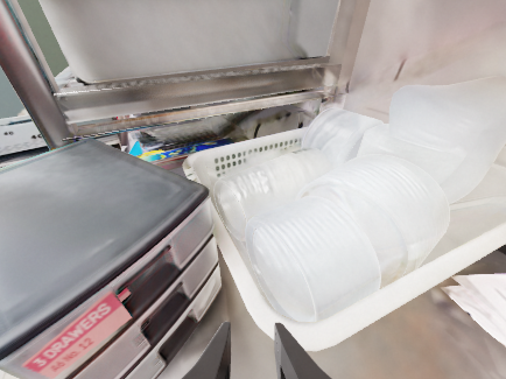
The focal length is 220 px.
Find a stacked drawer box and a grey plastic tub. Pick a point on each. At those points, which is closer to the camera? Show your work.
Stacked drawer box: at (114, 292), depth: about 13.9 cm
Grey plastic tub: at (90, 18), depth: about 26.4 cm
Comparison: 13.9 < 26.4
Closer: stacked drawer box
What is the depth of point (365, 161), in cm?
26.1
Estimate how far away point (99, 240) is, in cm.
15.5
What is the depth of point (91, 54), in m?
0.283
